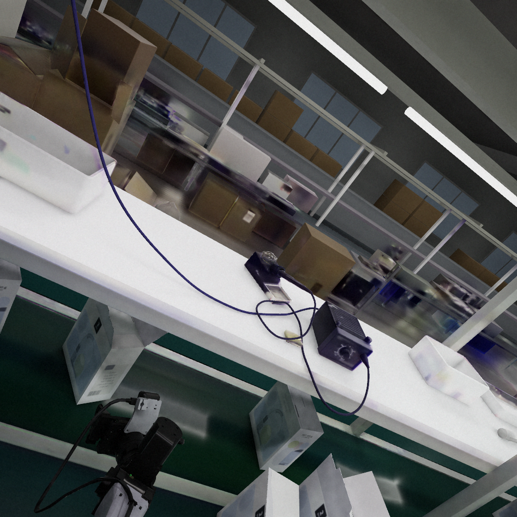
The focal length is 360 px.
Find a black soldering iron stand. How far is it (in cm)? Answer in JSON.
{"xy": [261, 273], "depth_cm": 94.6}
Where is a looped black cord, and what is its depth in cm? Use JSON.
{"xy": [263, 322], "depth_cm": 79.4}
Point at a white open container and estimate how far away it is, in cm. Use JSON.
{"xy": [466, 384], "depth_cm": 109.8}
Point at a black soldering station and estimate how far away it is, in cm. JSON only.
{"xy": [346, 342], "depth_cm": 83.0}
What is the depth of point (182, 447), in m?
0.980
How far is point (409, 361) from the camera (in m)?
1.154
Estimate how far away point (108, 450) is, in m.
0.699
